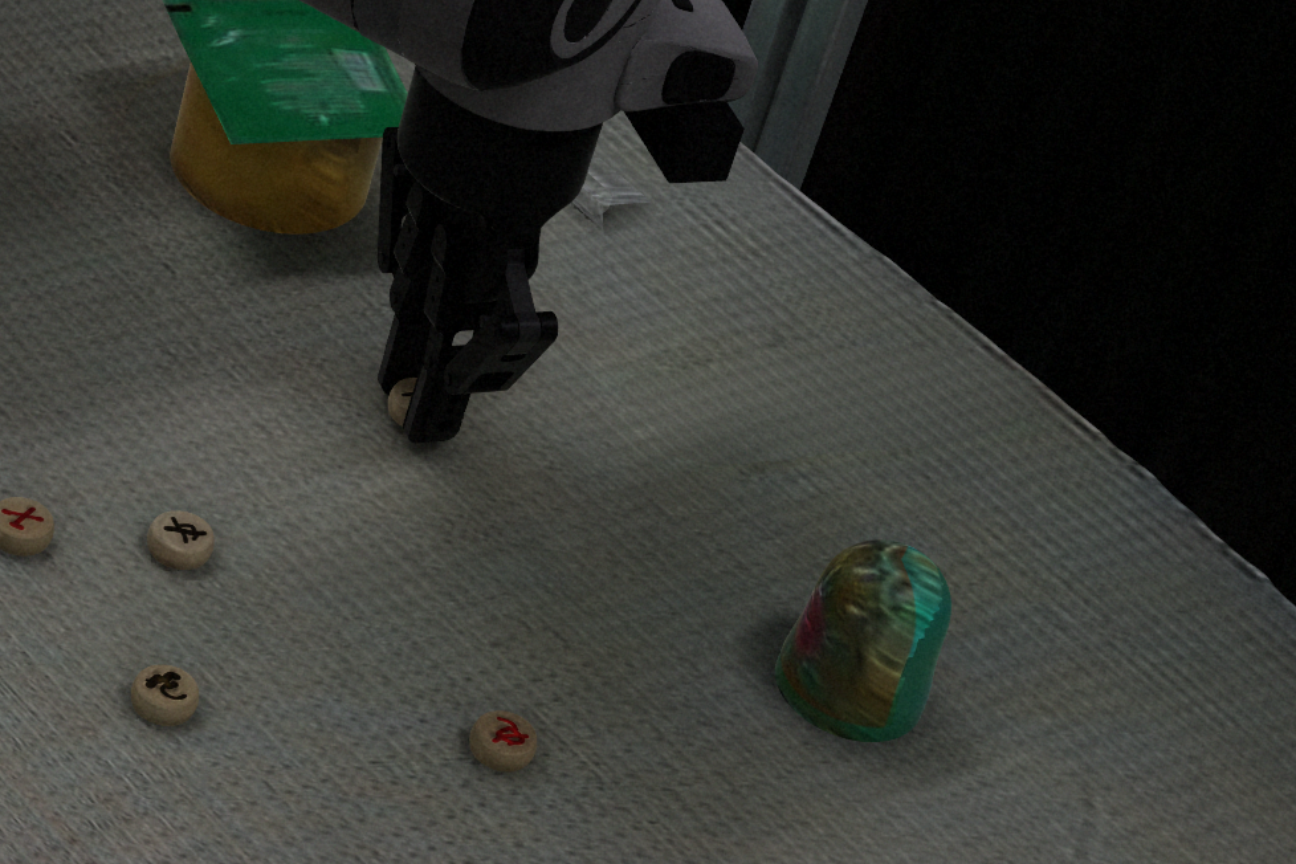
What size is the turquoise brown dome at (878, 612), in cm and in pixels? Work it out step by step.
Physical size: about 7.9 cm
Edges: (830, 734), (906, 544)
Size in the image = sqrt((906 - 830)^2 + (734 - 544)^2) = 205 px
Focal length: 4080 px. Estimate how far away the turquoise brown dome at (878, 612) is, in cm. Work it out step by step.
Distance = focal length * physical size / size in the image = 4080 * 7.9 / 205 = 157.2 cm
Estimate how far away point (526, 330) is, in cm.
156.2
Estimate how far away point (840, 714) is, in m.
1.580
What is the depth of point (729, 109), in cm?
156.1
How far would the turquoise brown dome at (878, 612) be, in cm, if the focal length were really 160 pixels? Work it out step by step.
Distance = focal length * physical size / size in the image = 160 * 7.9 / 205 = 6.2 cm
